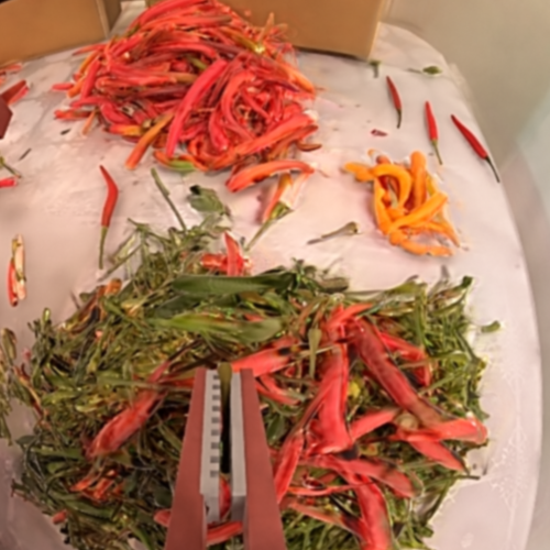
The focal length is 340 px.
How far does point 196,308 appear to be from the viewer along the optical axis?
154 millimetres

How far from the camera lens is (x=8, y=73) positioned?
0.983ft

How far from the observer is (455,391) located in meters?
0.153

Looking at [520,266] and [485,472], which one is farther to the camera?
[520,266]

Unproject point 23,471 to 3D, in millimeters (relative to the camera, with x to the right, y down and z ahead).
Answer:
(-147, 122, 137)

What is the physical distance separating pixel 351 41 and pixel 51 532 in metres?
0.514

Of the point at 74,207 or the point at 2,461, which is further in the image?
the point at 74,207

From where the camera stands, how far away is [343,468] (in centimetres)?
13.2

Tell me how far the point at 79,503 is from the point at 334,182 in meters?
0.270

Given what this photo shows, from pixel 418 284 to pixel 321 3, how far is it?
0.990ft

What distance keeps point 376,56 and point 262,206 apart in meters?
0.296

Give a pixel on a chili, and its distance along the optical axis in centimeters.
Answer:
(265, 364), 13.9 centimeters

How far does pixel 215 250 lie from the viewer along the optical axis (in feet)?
0.699

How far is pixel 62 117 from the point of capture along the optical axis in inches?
9.96

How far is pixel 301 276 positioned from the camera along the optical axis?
0.636ft

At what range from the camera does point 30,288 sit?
0.609ft

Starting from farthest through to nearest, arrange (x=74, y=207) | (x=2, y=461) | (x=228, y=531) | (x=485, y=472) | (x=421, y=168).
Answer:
(x=421, y=168) > (x=74, y=207) > (x=485, y=472) > (x=2, y=461) > (x=228, y=531)

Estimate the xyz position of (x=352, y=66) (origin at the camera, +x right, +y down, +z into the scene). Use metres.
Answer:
(0.098, -0.239, 0.332)
